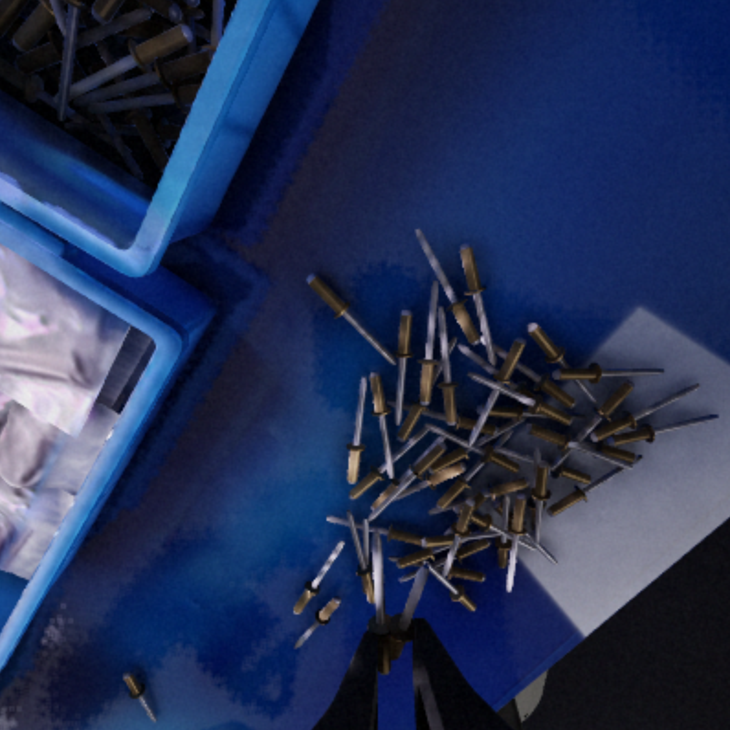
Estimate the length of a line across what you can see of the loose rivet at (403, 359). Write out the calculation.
Physical size ≈ 3.5 cm
Opposite edges: (403, 309), (403, 408)
Size in the image = 408 − 309 = 99 px
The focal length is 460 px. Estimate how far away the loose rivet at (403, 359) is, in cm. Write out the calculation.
Distance = focal length × physical size / size in the image = 460 × 3.5 / 99 = 16.3 cm
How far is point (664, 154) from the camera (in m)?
0.138
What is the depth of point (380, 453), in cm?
17.8
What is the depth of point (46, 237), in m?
0.099
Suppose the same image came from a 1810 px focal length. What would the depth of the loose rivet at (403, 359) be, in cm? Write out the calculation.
Distance = focal length × physical size / size in the image = 1810 × 3.5 / 99 = 64.0 cm
